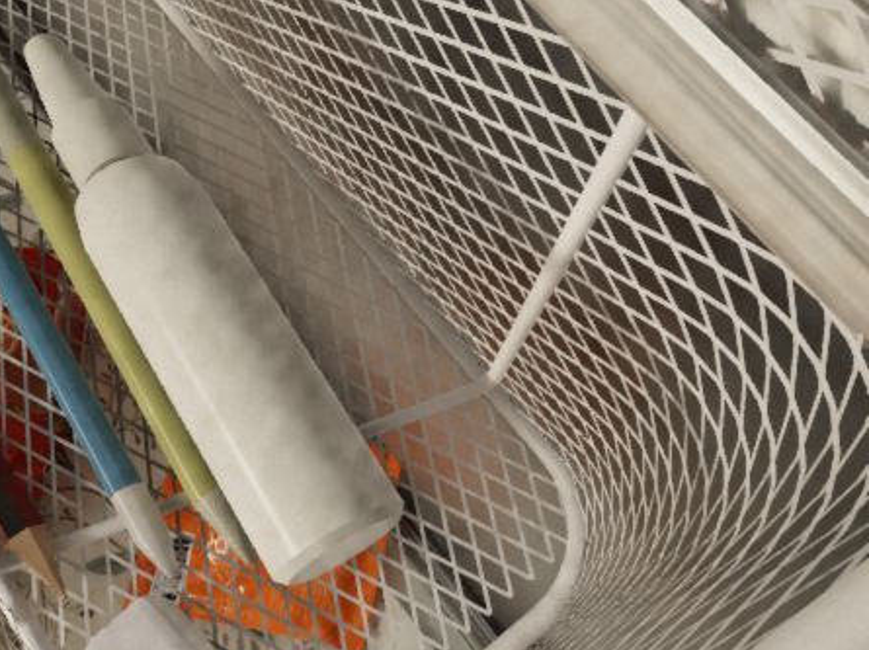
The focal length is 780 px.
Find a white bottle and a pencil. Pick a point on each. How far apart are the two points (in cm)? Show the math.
White bottle: pixel (252, 350), depth ≈ 13.0 cm
Pencil: pixel (14, 518), depth ≈ 13.9 cm
Difference in the image plane ≈ 5.3 cm
Depth difference = 13.9 − 13.0 = 0.9 cm
Straight-line distance = √(difference in the image plane² + depth difference²) = √(5.3² + 0.9²) = 5.4 cm
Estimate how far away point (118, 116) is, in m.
0.15
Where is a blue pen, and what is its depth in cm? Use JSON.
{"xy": [79, 389], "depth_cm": 14.9}
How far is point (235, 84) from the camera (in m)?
0.18
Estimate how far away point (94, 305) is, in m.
0.15
